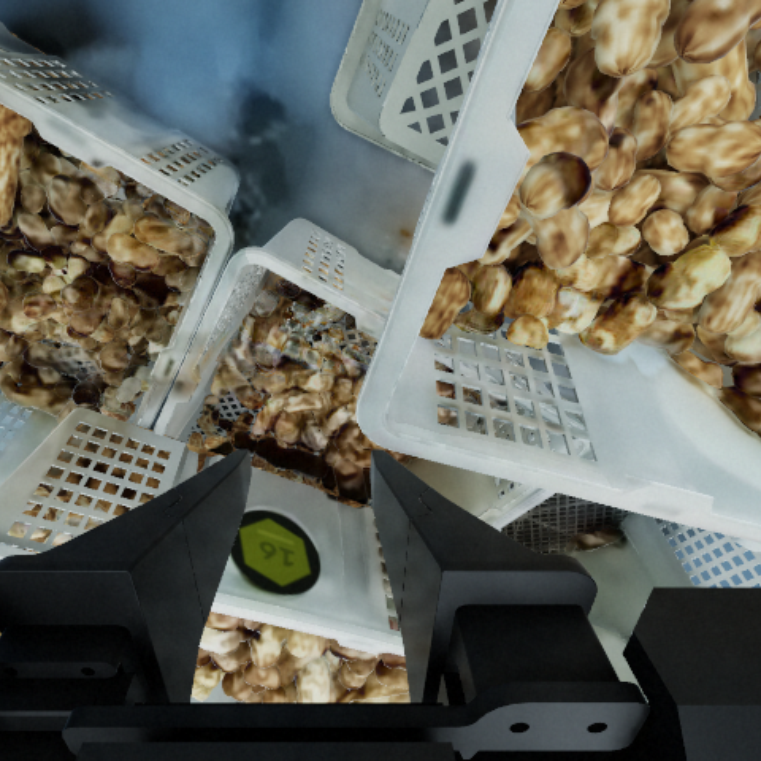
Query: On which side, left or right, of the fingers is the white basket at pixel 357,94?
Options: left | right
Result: right
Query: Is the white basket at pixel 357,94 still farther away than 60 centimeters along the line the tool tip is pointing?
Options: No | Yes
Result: No
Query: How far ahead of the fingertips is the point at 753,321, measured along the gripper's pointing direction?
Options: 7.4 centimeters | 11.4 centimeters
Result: 11.4 centimeters
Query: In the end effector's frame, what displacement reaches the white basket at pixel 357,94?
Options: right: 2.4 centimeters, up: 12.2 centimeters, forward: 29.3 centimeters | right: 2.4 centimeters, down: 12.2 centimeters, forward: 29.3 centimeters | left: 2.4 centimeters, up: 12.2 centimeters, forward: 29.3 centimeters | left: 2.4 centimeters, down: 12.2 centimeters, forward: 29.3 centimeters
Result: right: 2.4 centimeters, up: 12.2 centimeters, forward: 29.3 centimeters
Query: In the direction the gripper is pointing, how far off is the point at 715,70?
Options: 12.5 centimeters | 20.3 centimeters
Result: 12.5 centimeters
